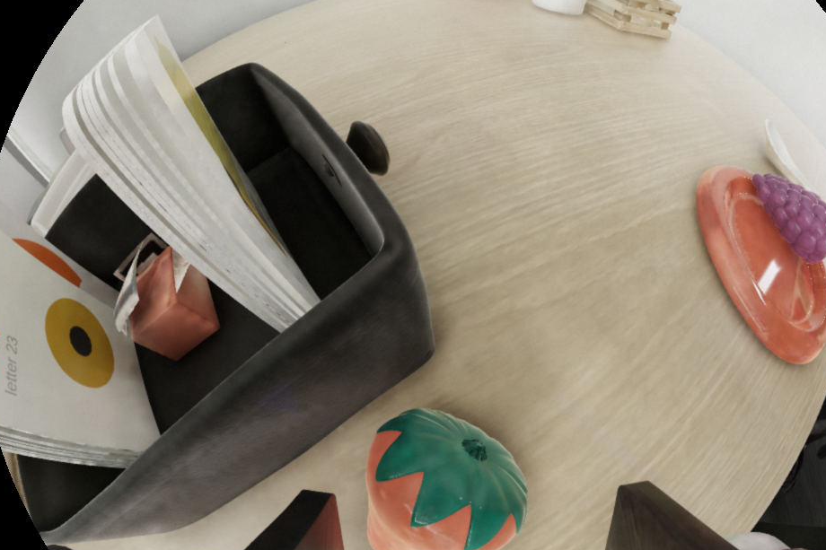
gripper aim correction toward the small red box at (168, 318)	106 mm left; 46 mm up.
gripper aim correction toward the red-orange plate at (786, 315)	186 mm right; 46 mm up.
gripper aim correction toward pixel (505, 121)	25 mm right; 161 mm up.
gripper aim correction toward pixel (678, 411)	84 mm right; 9 mm up.
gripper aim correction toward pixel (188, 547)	119 mm left; 54 mm down.
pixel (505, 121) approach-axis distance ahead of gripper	96 mm.
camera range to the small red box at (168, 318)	84 mm.
